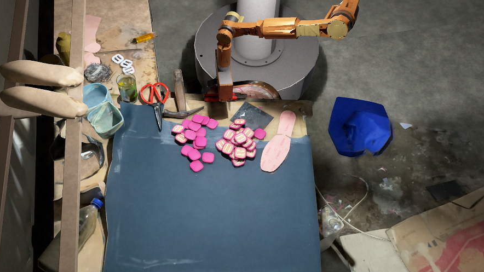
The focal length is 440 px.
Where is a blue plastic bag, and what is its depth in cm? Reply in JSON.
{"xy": [348, 122], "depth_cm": 205.5}
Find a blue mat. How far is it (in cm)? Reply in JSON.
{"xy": [209, 239], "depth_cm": 133.3}
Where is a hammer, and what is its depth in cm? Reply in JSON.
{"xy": [177, 74], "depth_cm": 158.2}
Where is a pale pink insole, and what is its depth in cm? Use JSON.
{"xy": [274, 149], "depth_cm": 148.4}
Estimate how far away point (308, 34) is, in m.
1.226
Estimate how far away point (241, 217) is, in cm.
137.5
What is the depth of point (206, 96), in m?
1.576
